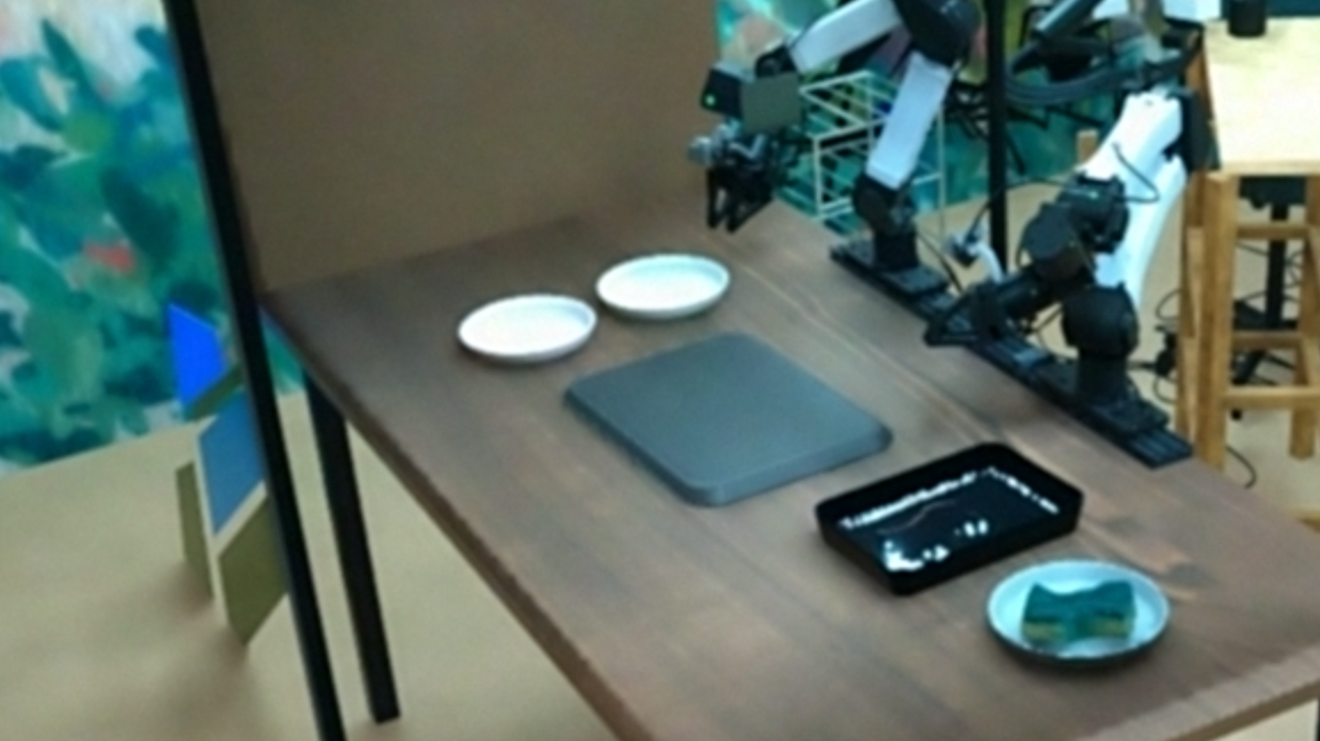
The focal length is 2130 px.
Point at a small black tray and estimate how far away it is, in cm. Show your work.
Position in the image: (987, 490)
Endpoints: (841, 557), (1061, 478)
Apparent size = √((1061 - 841)² + (557 - 478)²) = 234 px
True size ≈ 27.8 cm
Depth = focal length × true size / apparent size = 2130 × 27.8 / 234 = 253.1 cm
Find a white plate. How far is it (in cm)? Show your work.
Position in the image: (630, 287)
Endpoints: (597, 287), (725, 287)
Apparent size = 725 - 597 = 128 px
True size ≈ 18.3 cm
Depth = focal length × true size / apparent size = 2130 × 18.3 / 128 = 304.5 cm
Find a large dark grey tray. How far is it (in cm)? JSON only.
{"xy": [728, 412], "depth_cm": 269.5}
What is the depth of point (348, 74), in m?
3.104
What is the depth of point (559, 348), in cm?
288.9
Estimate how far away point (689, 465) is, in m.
2.582
